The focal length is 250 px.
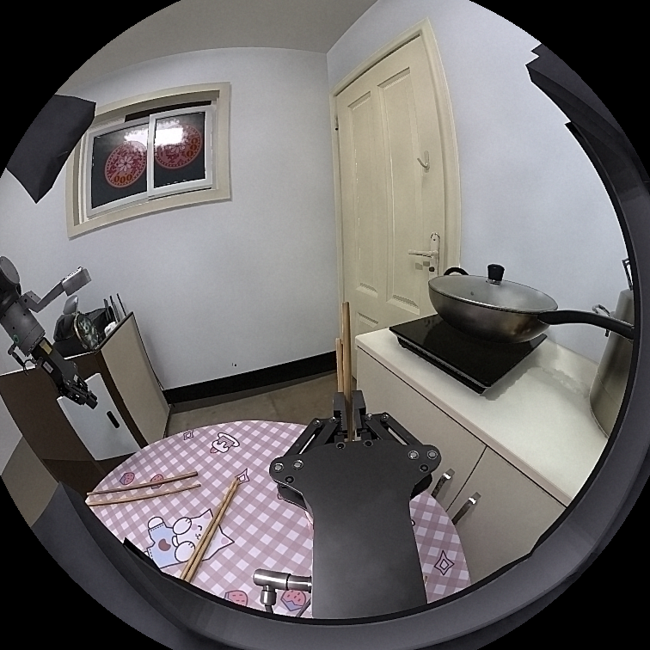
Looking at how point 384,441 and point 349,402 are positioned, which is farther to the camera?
point 349,402

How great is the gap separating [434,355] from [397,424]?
13.37 inches

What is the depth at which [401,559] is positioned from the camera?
0.061m

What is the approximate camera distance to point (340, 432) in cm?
14.3

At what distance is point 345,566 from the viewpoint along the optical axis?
6.2 centimetres

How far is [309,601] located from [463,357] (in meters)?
0.440

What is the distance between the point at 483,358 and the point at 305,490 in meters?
0.432

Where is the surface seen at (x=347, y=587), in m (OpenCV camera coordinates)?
(0.008, 0.096, 0.053)

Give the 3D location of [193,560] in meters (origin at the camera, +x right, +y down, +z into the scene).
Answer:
(-0.165, 0.292, 0.173)

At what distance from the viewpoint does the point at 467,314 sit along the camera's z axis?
0.413m

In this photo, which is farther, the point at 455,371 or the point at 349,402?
the point at 455,371

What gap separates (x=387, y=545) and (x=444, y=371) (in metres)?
0.427

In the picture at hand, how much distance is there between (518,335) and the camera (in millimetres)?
370

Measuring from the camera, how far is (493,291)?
1.392 feet

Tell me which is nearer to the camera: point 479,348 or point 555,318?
point 555,318

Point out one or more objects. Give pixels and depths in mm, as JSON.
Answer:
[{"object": "wok", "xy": [530, 325], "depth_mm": 347}, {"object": "wooden chopstick", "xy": [111, 502], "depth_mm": 212}]

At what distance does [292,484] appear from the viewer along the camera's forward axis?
3.96 inches

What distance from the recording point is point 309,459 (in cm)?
11.5
